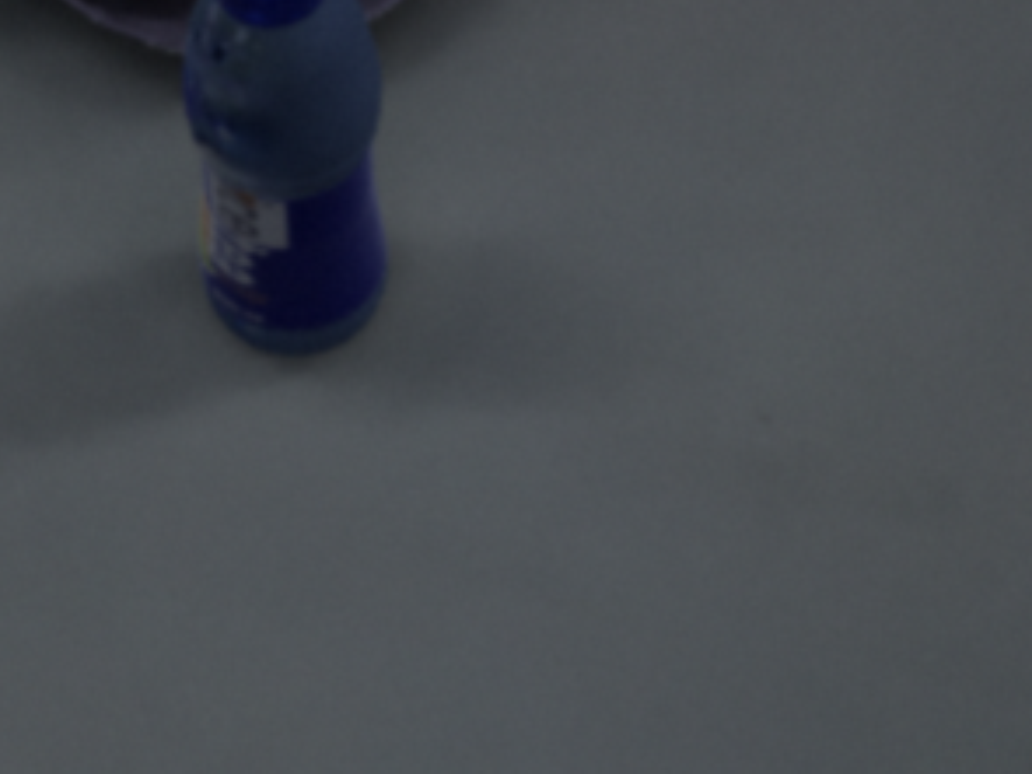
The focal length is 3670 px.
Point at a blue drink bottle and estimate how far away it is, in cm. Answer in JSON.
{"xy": [313, 120], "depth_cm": 129.7}
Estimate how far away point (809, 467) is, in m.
1.380
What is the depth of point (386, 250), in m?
1.413
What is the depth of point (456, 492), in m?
1.385
